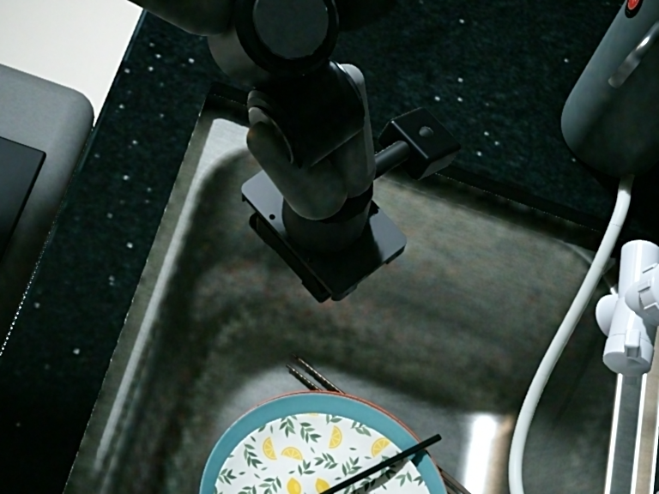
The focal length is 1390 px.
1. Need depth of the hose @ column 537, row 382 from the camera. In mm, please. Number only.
1194
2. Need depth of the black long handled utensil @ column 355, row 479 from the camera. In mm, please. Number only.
1203
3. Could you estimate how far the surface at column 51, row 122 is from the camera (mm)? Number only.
1878
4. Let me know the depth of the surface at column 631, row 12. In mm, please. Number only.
1086
